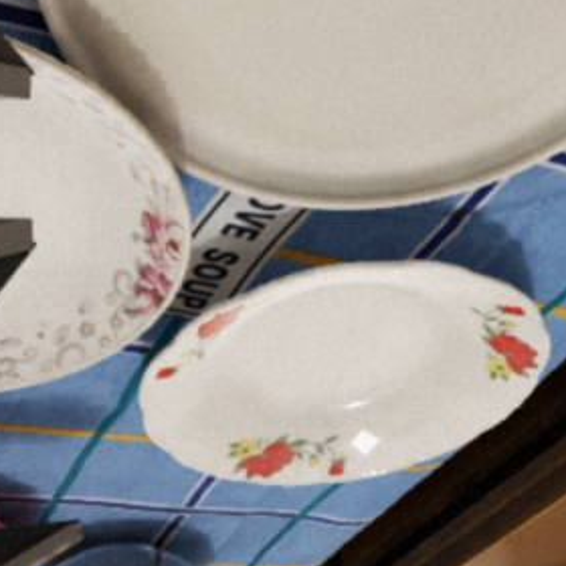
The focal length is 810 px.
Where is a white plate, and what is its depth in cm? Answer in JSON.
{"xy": [288, 407], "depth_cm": 40.5}
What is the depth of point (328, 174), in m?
0.295
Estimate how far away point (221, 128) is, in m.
0.273
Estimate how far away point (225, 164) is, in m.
0.283
